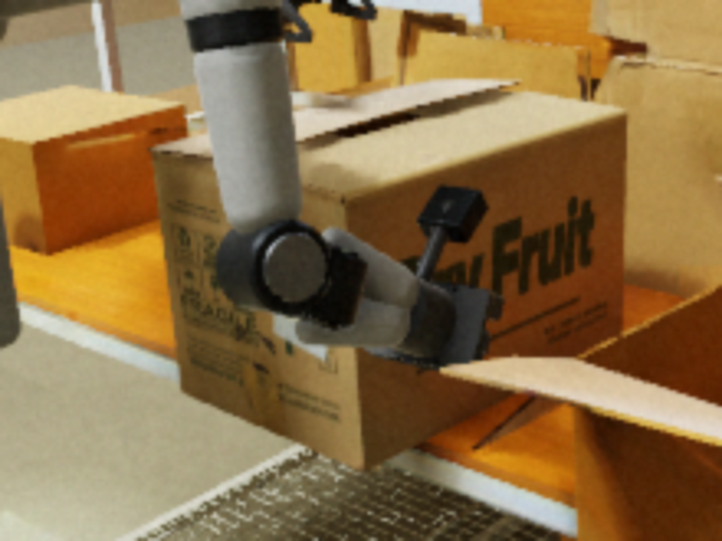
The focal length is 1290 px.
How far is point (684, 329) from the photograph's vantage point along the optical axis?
3.663ft

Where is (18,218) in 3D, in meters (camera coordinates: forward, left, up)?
(1.907, 0.489, 0.076)

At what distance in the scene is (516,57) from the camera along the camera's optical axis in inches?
66.37

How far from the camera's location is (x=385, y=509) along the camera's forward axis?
2.748 meters

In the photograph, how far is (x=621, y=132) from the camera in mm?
1381

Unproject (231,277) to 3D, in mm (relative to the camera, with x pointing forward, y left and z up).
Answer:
(881, 86, -4)

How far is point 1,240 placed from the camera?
122.3cm

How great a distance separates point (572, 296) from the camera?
138.8 cm

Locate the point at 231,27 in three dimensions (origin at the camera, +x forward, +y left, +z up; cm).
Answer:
(84.2, 8.3, 15.7)

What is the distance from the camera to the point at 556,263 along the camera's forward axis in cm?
135.6

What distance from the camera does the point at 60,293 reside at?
68.52 inches

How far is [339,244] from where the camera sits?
3.074 feet
